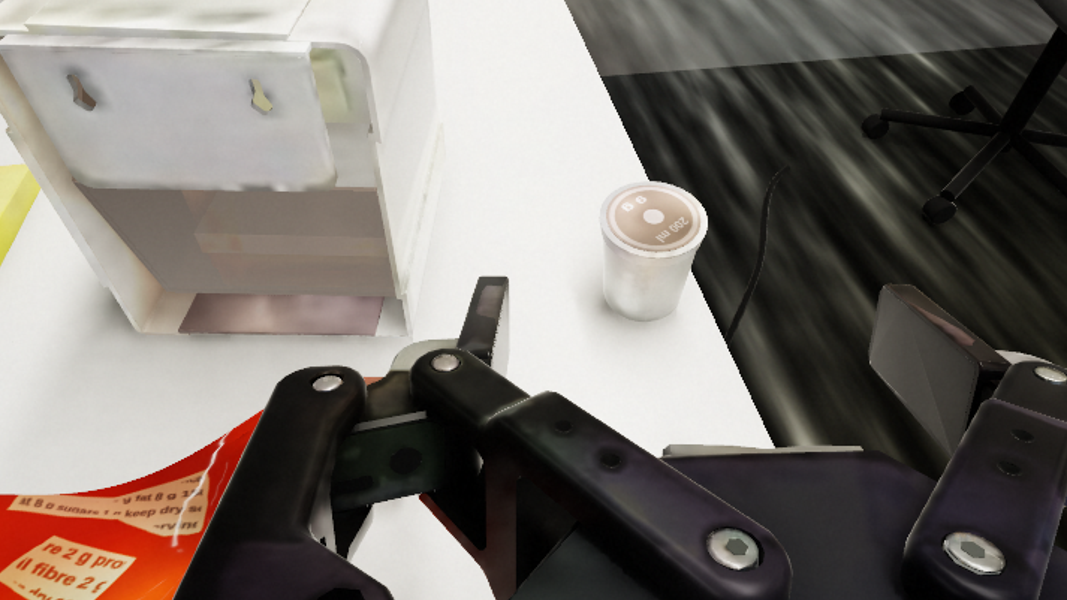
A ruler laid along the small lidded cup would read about 0.06 m.
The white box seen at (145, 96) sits 0.19 m from the camera.
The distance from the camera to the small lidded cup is 0.27 m.
